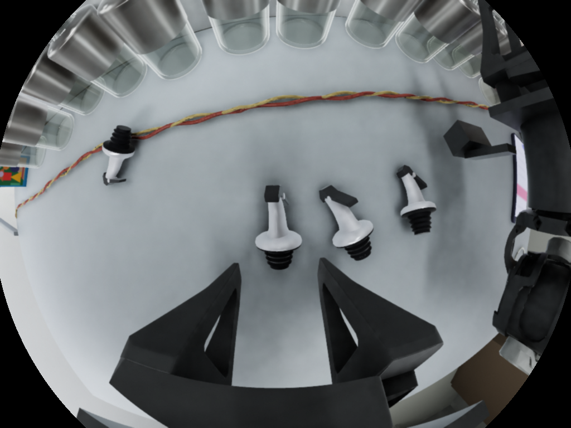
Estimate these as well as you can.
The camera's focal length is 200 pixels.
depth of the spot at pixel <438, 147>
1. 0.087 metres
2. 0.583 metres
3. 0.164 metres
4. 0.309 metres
3
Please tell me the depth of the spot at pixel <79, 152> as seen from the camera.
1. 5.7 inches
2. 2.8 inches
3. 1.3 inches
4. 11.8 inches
1
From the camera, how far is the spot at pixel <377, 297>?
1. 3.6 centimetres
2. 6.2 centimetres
2
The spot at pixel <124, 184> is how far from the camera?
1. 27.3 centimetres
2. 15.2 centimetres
2
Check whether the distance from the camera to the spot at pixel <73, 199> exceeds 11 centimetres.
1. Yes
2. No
1
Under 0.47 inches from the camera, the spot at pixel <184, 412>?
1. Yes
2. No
2
